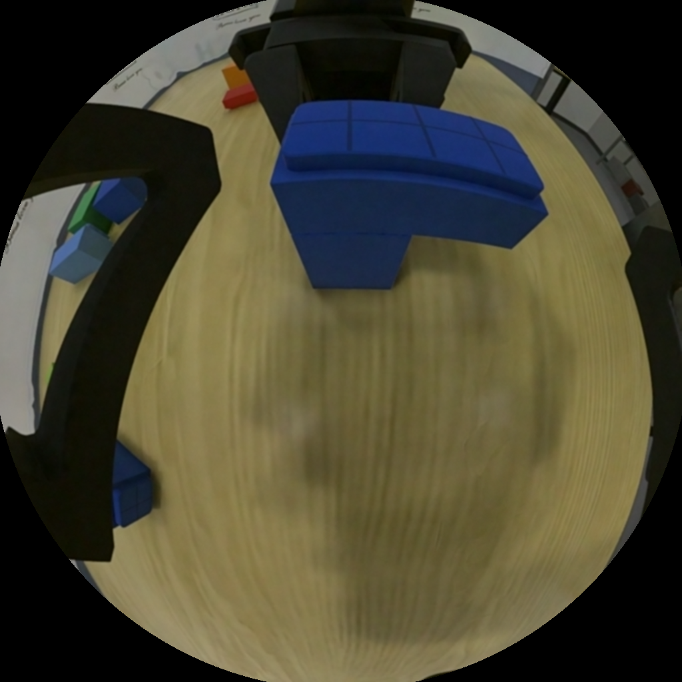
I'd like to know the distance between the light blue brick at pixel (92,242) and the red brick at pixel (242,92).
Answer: roughly 17.3 cm
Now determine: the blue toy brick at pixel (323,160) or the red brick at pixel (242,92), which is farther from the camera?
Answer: the red brick
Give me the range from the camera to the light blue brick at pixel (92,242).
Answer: roughly 9.1 cm
